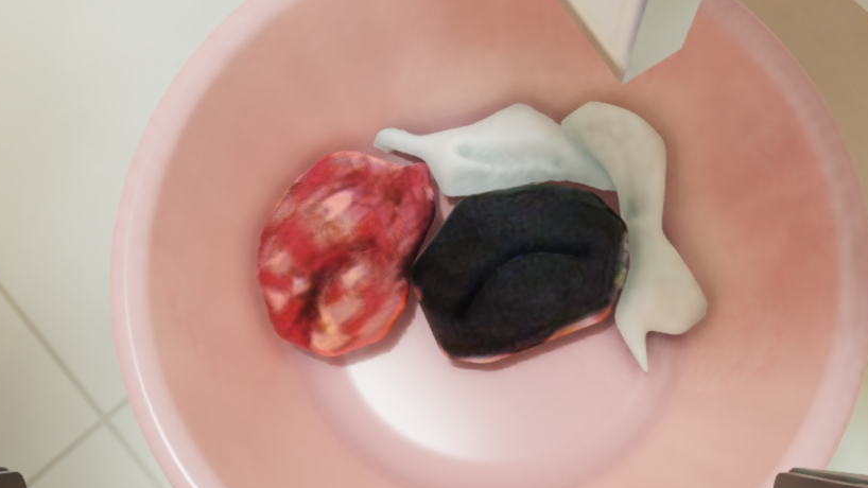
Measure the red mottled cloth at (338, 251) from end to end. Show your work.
Actual size ≈ 10.2 cm
Edges: (307, 348), (371, 153)
Apparent size = √((371 - 307)² + (348 - 153)²) = 205 px
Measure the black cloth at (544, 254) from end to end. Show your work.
Actual size ≈ 11.0 cm
Edges: (418, 302), (626, 224)
Apparent size = √((626 - 418)² + (302 - 224)²) = 222 px
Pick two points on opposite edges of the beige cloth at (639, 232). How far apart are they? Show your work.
Actual size ≈ 11.8 cm
Edges: (604, 102), (667, 333)
Apparent size = √((667 - 604)² + (333 - 102)²) = 239 px
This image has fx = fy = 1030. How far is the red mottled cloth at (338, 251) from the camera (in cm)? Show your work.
Depth = focal length × actual size / apparent size = 1030 × 10.2 / 205 = 51.2 cm
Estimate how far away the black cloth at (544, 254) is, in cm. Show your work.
Depth = focal length × actual size / apparent size = 1030 × 11.0 / 222 = 51.0 cm
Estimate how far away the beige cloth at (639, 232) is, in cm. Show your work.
Depth = focal length × actual size / apparent size = 1030 × 11.8 / 239 = 50.9 cm
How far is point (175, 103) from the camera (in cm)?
44.3
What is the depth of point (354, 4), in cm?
48.0
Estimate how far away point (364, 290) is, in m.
0.489
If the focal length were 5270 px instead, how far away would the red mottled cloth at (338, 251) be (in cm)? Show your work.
Depth = focal length × actual size / apparent size = 5270 × 10.2 / 205 = 262.2 cm
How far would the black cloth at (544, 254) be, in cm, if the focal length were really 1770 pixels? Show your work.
Depth = focal length × actual size / apparent size = 1770 × 11.0 / 222 = 87.7 cm
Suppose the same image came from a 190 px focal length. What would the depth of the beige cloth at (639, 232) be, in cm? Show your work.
Depth = focal length × actual size / apparent size = 190 × 11.8 / 239 = 9.4 cm
